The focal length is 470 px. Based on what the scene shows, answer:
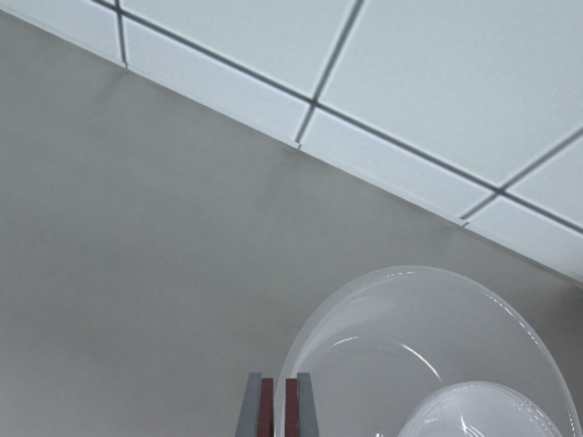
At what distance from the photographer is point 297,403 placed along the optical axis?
0.113 m

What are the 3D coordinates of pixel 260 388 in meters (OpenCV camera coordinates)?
(-0.008, 0.043, 0.118)

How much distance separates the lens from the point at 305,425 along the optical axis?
0.106 meters

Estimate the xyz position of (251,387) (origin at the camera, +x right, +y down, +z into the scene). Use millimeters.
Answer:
(-10, 43, 118)

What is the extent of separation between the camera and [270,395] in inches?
4.59

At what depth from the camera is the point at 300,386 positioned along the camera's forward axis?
0.119 metres

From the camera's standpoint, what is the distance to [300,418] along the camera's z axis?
0.108 metres

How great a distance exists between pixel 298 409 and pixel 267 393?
1.0cm

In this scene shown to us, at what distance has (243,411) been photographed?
0.361ft

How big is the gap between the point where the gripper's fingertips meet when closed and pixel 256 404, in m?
0.018

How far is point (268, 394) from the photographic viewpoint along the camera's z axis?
0.384ft

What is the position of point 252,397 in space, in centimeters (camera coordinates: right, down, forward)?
(-1.0, 4.4, 11.5)

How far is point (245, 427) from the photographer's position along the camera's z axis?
4.14 inches

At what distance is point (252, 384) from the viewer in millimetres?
120

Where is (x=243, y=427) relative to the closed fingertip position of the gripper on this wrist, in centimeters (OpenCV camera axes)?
(-0.8, -0.6, -2.2)

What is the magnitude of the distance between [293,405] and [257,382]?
0.012 m

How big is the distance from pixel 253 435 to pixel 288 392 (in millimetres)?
17
